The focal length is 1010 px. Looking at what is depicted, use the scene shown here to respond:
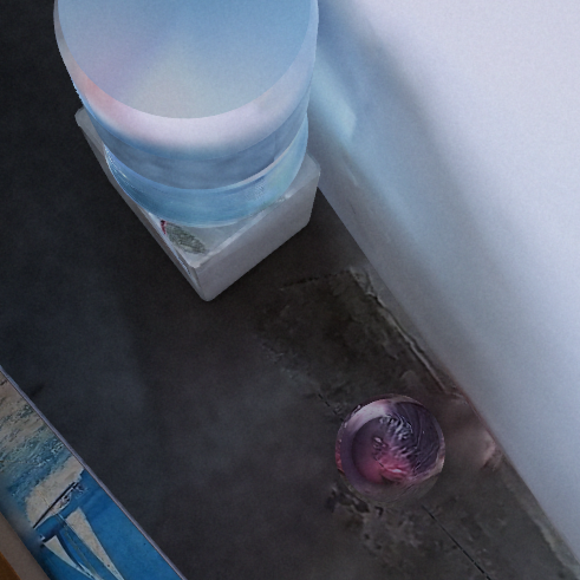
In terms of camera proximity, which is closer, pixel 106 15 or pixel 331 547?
pixel 106 15

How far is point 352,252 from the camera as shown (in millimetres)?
1766

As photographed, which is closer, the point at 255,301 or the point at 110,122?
the point at 110,122

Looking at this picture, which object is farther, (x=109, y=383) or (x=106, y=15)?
(x=109, y=383)

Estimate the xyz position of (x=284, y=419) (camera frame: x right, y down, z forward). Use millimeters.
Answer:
(-9, 219, 1718)

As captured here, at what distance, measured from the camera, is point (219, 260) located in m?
1.475

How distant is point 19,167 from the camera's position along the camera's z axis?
1.771 m

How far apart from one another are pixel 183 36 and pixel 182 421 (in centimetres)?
86.2

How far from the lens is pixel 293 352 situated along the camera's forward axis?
1.736 m

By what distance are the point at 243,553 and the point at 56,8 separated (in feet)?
3.255

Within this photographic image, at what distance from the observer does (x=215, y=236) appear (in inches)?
55.79

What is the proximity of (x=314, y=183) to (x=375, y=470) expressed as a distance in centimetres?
52.0

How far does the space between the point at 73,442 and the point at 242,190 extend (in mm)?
650

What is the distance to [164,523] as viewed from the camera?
1687 millimetres

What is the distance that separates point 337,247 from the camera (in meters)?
1.767

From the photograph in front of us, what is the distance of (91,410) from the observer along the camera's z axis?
1.711m

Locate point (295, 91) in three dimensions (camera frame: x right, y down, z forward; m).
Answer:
(0.006, -0.207, 1.047)
